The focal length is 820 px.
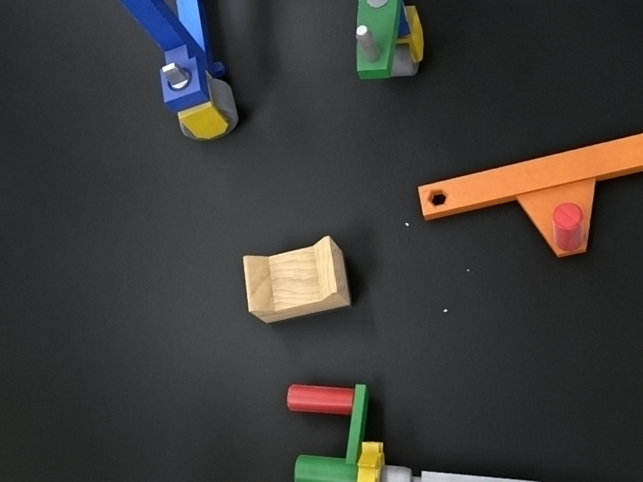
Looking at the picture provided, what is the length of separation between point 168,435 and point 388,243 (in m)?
0.186

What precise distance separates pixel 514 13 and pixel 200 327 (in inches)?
11.67

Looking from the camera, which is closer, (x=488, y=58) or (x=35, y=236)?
(x=488, y=58)

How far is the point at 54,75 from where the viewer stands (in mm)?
651

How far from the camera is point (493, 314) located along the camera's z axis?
1.604 feet

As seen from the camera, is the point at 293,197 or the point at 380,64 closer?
the point at 380,64

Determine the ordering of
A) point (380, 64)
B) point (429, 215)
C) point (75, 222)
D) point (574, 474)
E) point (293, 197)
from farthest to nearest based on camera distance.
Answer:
point (75, 222), point (293, 197), point (429, 215), point (380, 64), point (574, 474)

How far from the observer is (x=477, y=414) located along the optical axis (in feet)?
1.551

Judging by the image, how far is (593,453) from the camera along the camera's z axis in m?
0.449

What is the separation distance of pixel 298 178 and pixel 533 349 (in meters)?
0.191

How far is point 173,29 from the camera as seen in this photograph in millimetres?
527

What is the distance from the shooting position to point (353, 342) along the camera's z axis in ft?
1.667

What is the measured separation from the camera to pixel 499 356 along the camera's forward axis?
0.480 metres

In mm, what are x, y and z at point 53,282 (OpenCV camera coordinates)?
(-192, 30, 587)

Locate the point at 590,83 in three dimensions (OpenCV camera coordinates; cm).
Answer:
(17.0, -9.9, 51.9)

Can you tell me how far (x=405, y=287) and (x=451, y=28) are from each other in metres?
0.184

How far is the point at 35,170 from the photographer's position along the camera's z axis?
0.625 m
